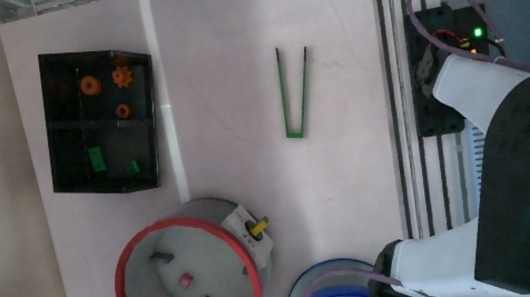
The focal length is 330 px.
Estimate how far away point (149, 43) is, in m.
0.61
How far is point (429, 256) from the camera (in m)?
0.30
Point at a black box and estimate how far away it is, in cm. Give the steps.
Position in the image: (68, 145)
Endpoints: (94, 51), (104, 193)
Size in the image = sqrt((104 - 94)^2 + (193 - 51)^2) = 142 px
True size ≈ 24.1 cm
Distance = focal length * true size / size in the image = 330 * 24.1 / 142 = 56.0 cm
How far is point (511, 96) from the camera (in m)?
0.21
